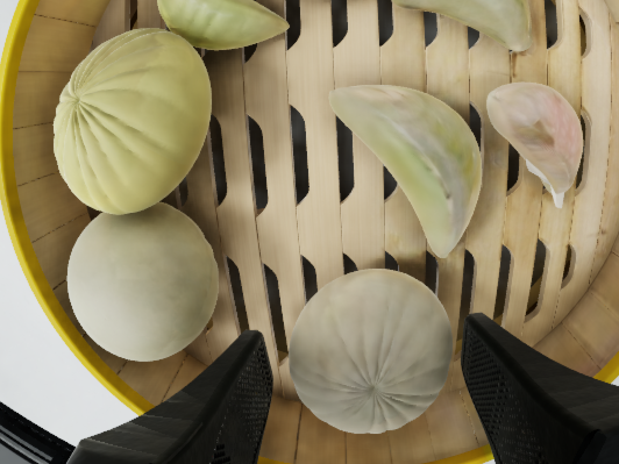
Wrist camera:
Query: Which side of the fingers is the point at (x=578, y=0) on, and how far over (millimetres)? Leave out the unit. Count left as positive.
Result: -74
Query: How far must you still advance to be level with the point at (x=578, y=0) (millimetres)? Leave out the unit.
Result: 18
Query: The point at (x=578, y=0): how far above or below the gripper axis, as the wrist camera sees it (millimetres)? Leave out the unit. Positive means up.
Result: 117
